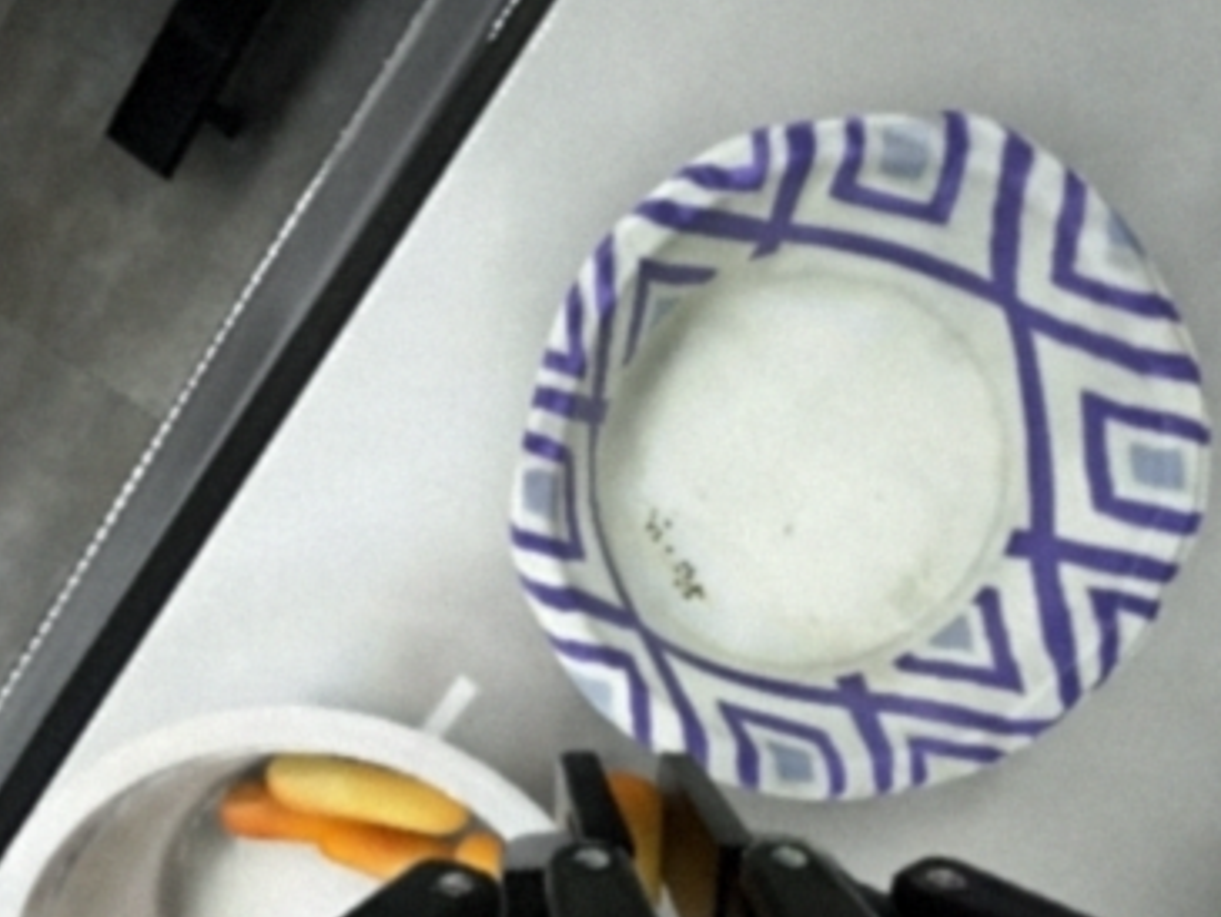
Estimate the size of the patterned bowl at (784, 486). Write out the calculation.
Actual span ≈ 14.9 cm
Edge pixels: (575, 681), (1133, 234)
Apparent span = √((1133 - 575)² + (681 - 234)²) = 715 px
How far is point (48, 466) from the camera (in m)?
1.12
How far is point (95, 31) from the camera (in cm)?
101.7
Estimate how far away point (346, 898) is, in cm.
26.2
